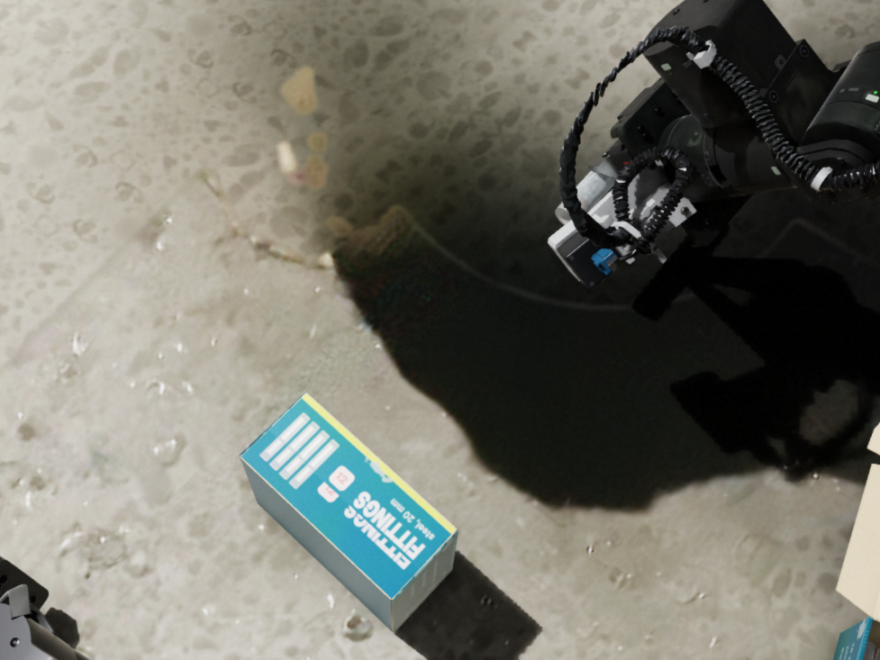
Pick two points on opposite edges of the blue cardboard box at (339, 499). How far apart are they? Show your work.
Physical size ≈ 16.0 cm
Opposite edges: (266, 429), (434, 589)
Apparent size = √((434 − 266)² + (589 − 429)²) = 232 px
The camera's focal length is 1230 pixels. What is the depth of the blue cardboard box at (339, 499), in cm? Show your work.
Distance from the camera = focal length × physical size ÷ apparent size = 1230 × 16.0 ÷ 232 = 84.8 cm
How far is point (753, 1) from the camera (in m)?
0.679
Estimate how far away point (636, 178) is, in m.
0.789
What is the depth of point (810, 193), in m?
0.694
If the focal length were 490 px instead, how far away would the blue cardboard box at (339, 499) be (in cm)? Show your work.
Distance from the camera = focal length × physical size ÷ apparent size = 490 × 16.0 ÷ 232 = 33.8 cm
